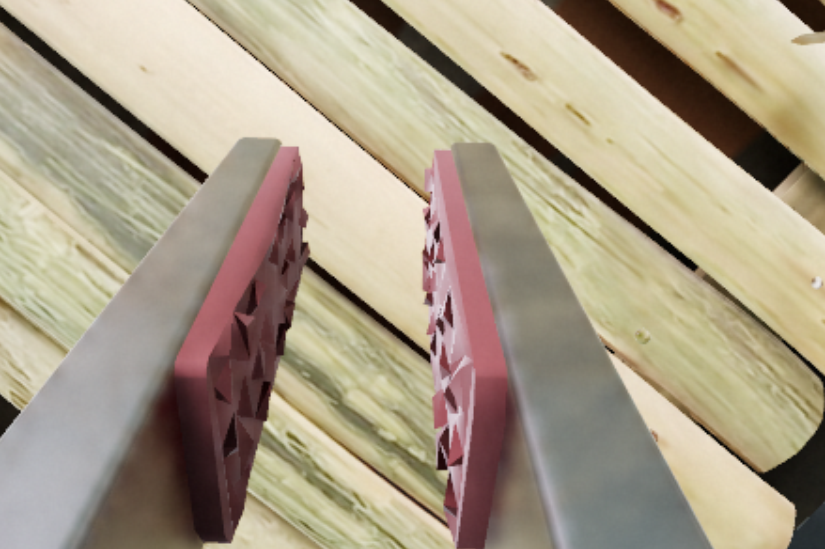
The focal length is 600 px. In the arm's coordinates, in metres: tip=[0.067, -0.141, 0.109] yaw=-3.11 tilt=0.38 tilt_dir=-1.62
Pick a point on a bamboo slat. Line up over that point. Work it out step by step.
Bamboo slat: at (818, 106)
Going straight down, the gripper lands at: (367, 185)
Gap right in the picture ≈ 0.115 m
Gap up in the picture ≈ 0.021 m
Picture right, in the arm's axes = (cos(yaw), sin(yaw)) = (cos(-3.11), sin(-3.11)) = (-1.000, -0.032)
Picture up, in the arm's axes = (-sin(yaw), cos(yaw)) = (0.032, -1.000)
Move = gap right * picture right + gap up * picture up = 0.115 * (-1.000, -0.032) + 0.021 * (0.032, -1.000) = (-0.114, -0.025) m
Goal = tip + move = (0.067, -0.141) + (-0.114, -0.025) = (-0.047, -0.166) m
Distance to move = sqrt((-0.114)^2 + (-0.025)^2) = 0.117 m
Already lined up (within 0.02 m)? 0.117 >= 0.02, so no
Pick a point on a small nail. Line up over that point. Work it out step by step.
Small nail: at (799, 40)
Going straight down, the gripper lands at: (367, 185)
Gap right in the picture ≈ 0.063 m
Gap up in the picture ≈ 0.024 m
Picture right, in the arm's axes = (cos(yaw), sin(yaw)) = (cos(-3.11), sin(-3.11)) = (-1.000, -0.032)
Picture up, in the arm's axes = (-sin(yaw), cos(yaw)) = (0.032, -1.000)
Move = gap right * picture right + gap up * picture up = 0.063 * (-1.000, -0.032) + 0.024 * (0.032, -1.000) = (-0.062, -0.026) m
Goal = tip + move = (0.067, -0.141) + (-0.062, -0.026) = (0.005, -0.167) m
Distance to move = sqrt((-0.062)^2 + (-0.026)^2) = 0.067 m
Already lined up (within 0.02 m)? 0.067 >= 0.02, so no
